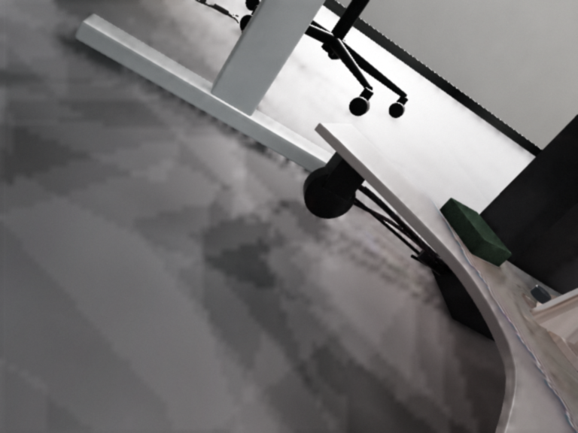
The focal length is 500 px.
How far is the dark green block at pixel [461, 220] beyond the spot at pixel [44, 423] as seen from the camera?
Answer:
365 mm
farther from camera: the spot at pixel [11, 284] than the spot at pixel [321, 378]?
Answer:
no
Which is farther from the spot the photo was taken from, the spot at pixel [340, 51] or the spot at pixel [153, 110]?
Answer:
the spot at pixel [340, 51]
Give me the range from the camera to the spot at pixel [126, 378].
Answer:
371 mm
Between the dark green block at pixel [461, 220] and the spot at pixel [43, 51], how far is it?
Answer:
614 mm
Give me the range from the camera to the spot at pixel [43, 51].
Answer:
682 mm
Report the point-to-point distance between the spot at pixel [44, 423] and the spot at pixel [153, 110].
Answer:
516 mm
